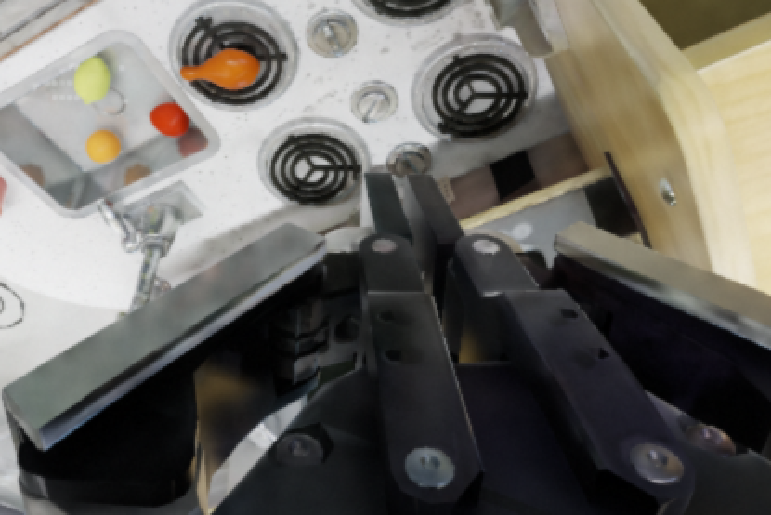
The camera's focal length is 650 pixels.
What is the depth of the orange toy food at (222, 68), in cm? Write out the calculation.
Real span ≈ 8.0 cm
Opposite edges: (180, 68), (259, 68)
Apparent span = 259 - 180 = 79 px
Distance = focal length · real span / apparent span = 650 · 8.0 / 79 = 65.8 cm
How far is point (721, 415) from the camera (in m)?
0.101
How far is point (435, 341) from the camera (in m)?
0.089
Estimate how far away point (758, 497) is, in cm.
7.4
